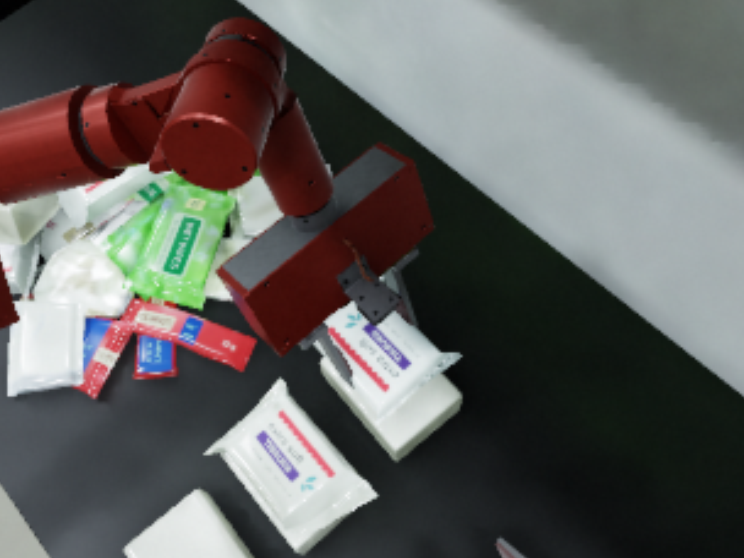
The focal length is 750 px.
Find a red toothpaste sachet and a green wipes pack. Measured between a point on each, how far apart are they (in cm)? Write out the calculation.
Red toothpaste sachet: at (204, 341), depth ≈ 80.1 cm
Green wipes pack: at (140, 223), depth ≈ 86.7 cm
Offset across the image ≈ 15.6 cm
Depth offset = 86.7 - 80.1 = 6.6 cm
Total distance = sqrt(offset across the image^2 + depth offset^2) = sqrt(15.6^2 + 6.6^2) = 16.9 cm
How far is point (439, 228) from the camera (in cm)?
84.6
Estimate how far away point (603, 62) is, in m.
0.58
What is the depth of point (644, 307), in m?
0.76
